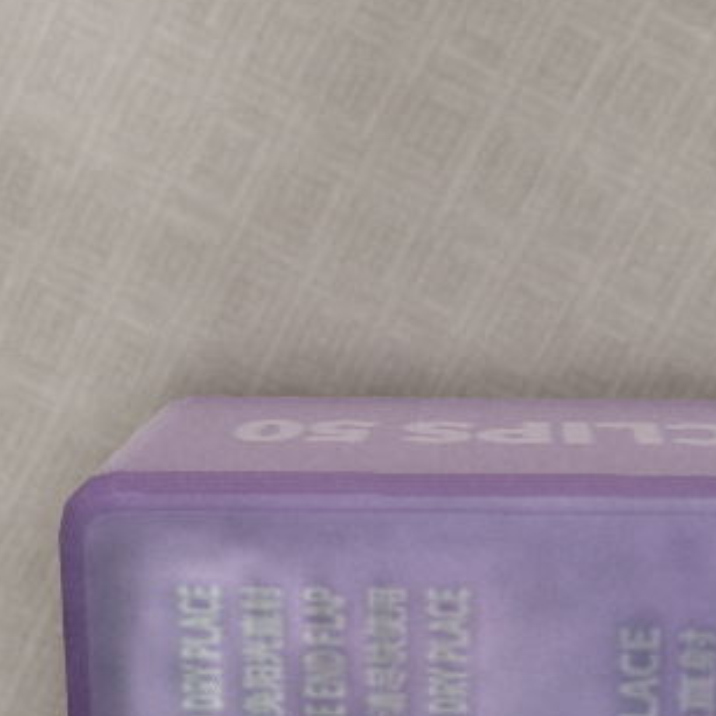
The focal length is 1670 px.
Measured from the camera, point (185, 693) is 5.1 inches away.
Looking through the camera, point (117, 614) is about 5.1 inches away.
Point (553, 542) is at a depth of 4.9 inches.
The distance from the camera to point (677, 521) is 4.9 inches.
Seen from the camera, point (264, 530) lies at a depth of 5.0 inches.
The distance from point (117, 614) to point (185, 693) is 0.3 inches.
